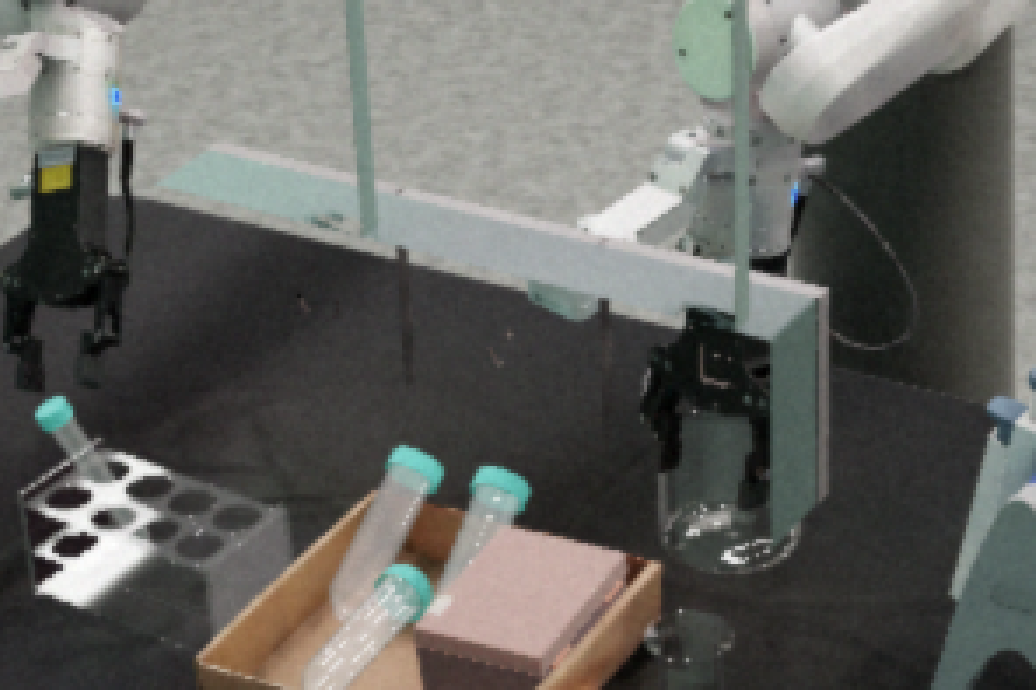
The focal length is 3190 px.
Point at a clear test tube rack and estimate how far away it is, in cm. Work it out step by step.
Position in the image: (173, 607)
Opposite edges: (121, 623), (175, 473)
Size in pixels = √((175 - 121)² + (623 - 473)²) = 159 px
True size ≈ 9.8 cm
Distance from the camera = focal length · true size / size in pixels = 3190 · 9.8 / 159 = 196.6 cm
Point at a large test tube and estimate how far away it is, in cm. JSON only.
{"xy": [358, 646], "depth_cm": 187.4}
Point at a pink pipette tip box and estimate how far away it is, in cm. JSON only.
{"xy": [533, 597], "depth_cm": 184.8}
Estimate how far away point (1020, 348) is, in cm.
359.7
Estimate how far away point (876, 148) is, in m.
2.304
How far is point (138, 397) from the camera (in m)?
2.206
